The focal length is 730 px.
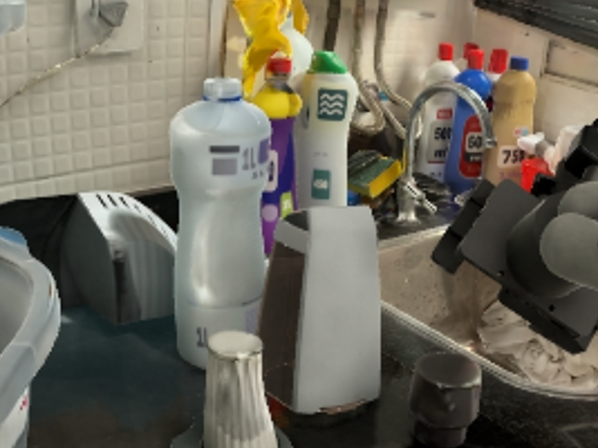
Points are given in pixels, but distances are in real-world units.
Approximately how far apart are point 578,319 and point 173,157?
345mm

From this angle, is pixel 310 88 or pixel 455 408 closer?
pixel 455 408

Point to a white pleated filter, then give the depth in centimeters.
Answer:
(229, 379), 49.5 centimeters

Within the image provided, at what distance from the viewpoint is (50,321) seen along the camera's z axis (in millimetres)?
436

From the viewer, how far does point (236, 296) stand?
62.2 cm

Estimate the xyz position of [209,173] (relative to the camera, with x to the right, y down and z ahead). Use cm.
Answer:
(-7.2, -4.0, 58.0)

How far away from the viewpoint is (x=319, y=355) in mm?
569

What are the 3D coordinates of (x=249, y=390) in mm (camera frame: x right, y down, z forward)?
(-37, 115, 502)

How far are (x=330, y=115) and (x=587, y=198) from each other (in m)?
0.523

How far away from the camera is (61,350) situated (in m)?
0.672

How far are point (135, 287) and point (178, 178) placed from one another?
13.6cm

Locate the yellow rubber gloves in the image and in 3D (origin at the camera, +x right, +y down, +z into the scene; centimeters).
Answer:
(263,43), at (-4.7, -21.1, 84.3)

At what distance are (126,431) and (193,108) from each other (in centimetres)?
26.2

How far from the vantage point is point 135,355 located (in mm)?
670

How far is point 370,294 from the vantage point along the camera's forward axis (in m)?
0.582

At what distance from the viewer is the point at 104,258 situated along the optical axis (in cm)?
67.2

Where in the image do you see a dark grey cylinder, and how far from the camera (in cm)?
(442, 424), 52.5 cm

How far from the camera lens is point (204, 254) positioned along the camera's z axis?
0.610 m
